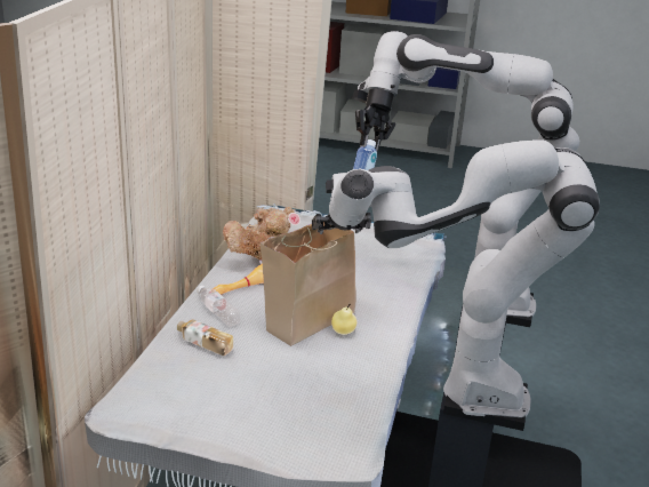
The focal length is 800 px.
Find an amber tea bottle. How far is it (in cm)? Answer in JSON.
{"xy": [222, 343], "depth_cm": 225.7}
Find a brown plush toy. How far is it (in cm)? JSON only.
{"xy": [256, 233], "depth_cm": 269.0}
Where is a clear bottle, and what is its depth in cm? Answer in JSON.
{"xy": [231, 312], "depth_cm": 240.0}
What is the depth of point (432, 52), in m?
2.197
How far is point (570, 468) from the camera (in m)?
2.738
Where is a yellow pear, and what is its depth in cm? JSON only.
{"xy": [347, 318], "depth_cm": 236.0}
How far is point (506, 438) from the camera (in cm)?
286.2
